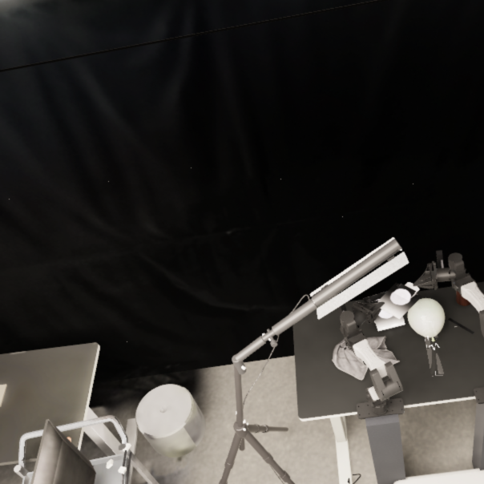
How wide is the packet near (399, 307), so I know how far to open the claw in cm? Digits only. 15
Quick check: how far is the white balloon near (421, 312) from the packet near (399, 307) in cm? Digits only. 24
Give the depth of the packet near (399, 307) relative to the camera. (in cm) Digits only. 259
